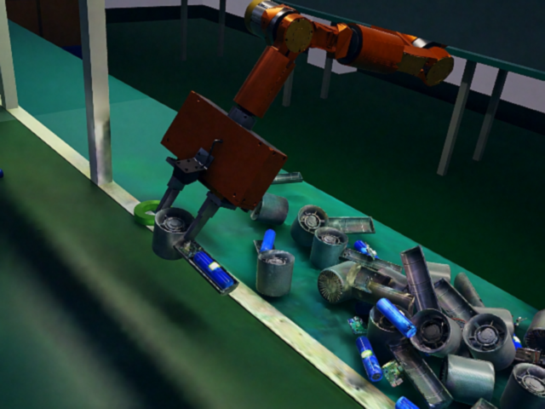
> How far is the spot at pixel x=194, y=104 from where the picture was taken in centimeters?
72.0
> the depth at the grey fan housing at x=272, y=283 in centimeters?
77.5
> the depth at the spot at pixel x=370, y=42 in centimeters?
77.5
> Judge whether the spot at pixel x=51, y=62 lies more than 100cm away from the camera.
Yes.
